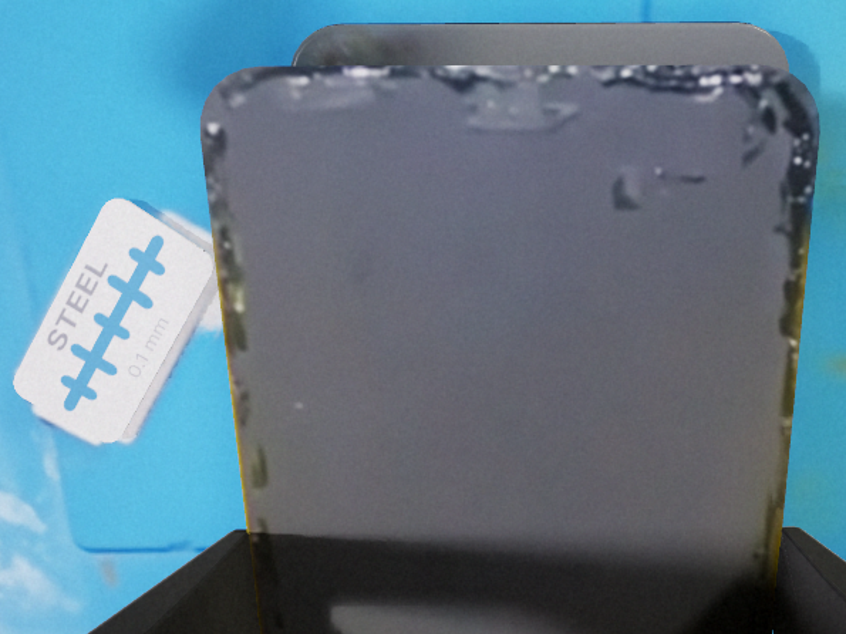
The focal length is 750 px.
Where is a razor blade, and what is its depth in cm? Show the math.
Position in the image: (105, 324)
Edges: (59, 290), (169, 351)
Size in the image = sqrt((169 - 59)**2 + (351 - 290)**2) = 126 px
Real size ~ 2.0 cm
Depth = focal length * real size / size in the image = 750 * 2.0 / 126 = 11.9 cm
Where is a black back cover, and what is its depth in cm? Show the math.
Position in the image: (390, 238)
Edges: (229, 373), (795, 373)
Size in the image = 795 - 229 = 566 px
Real size ~ 7.4 cm
Depth = focal length * real size / size in the image = 750 * 7.4 / 566 = 9.8 cm
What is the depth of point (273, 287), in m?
0.093
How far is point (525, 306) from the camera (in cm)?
9.5
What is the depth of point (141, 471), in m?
0.135
